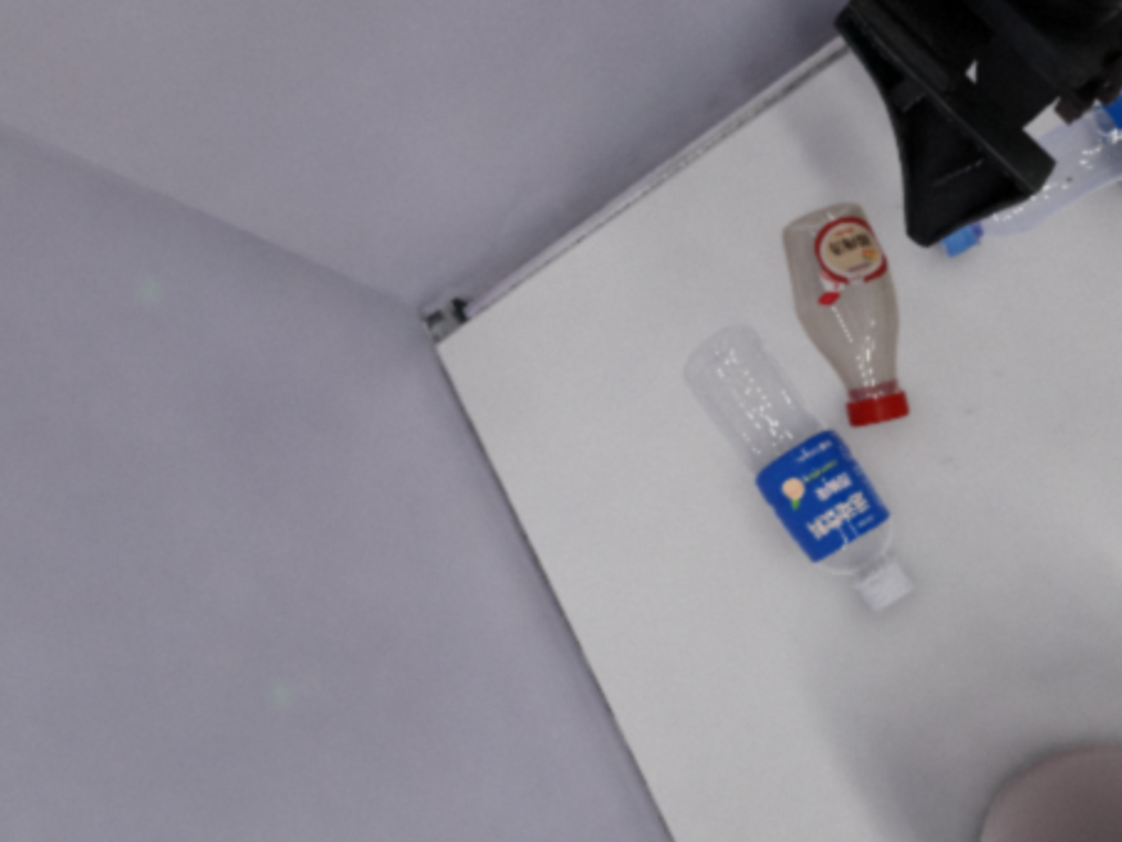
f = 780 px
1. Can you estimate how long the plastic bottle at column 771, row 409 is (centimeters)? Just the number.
19
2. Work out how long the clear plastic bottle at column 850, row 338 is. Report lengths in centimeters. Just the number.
13
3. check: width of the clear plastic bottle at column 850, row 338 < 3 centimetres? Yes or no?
No
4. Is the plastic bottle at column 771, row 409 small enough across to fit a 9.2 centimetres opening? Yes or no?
Yes
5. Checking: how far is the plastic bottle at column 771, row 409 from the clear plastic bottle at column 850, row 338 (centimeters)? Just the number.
7
